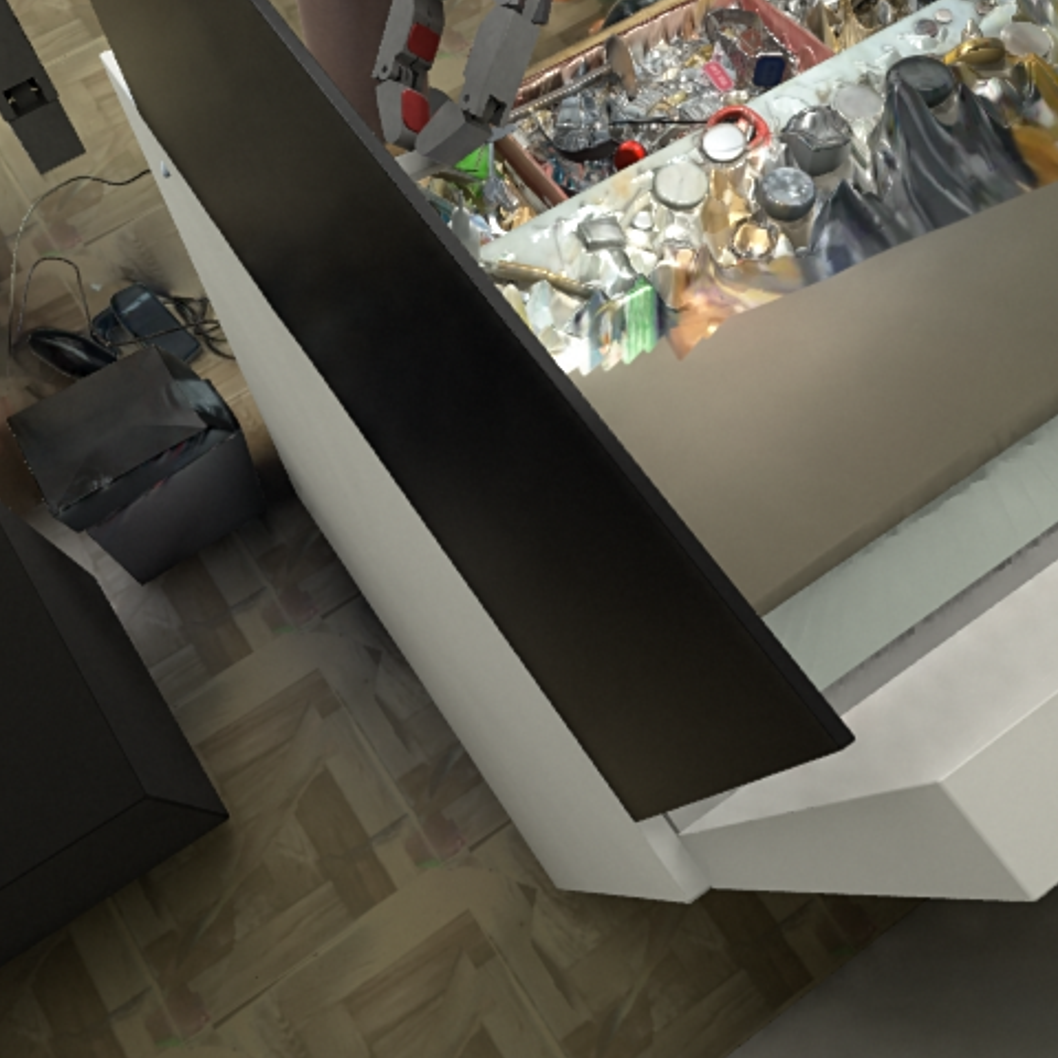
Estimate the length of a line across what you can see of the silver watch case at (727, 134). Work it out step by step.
True size ≈ 5.5 cm
Endpoints: (703, 152), (758, 114)
Size in the image = sqrt((758 - 703)^2 + (152 - 114)^2) = 67 px
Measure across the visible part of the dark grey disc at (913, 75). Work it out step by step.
True size ≈ 5.2 cm
Endpoints: (888, 68), (954, 89)
Size in the image = sqrt((954 - 888)^2 + (89 - 68)^2) = 69 px
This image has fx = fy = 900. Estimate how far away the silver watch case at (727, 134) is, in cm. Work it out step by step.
Depth = focal length * true size / size in the image = 900 * 5.5 / 67 = 73.9 cm
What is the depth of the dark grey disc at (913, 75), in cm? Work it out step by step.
Depth = focal length * true size / size in the image = 900 * 5.2 / 69 = 67.8 cm
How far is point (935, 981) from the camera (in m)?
1.120
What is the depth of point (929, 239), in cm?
68.3
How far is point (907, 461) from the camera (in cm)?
62.9
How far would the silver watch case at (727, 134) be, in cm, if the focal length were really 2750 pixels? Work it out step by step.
Depth = focal length * true size / size in the image = 2750 * 5.5 / 67 = 225.7 cm
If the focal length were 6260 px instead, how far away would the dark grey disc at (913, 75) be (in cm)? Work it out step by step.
Depth = focal length * true size / size in the image = 6260 * 5.2 / 69 = 471.8 cm
